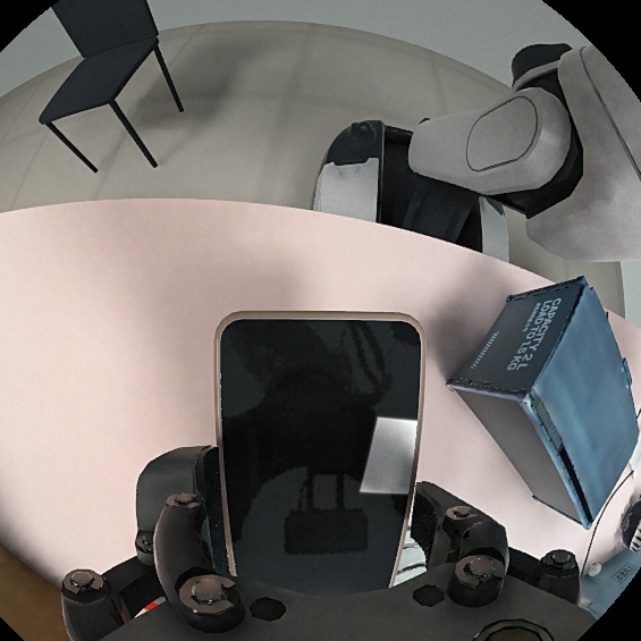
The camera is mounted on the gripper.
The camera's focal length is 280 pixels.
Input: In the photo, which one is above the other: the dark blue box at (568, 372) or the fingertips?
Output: the dark blue box at (568, 372)
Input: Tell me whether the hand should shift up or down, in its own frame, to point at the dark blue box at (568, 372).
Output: up
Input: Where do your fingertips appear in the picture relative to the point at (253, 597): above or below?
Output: above
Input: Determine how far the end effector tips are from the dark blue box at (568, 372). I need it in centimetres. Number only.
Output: 16.8
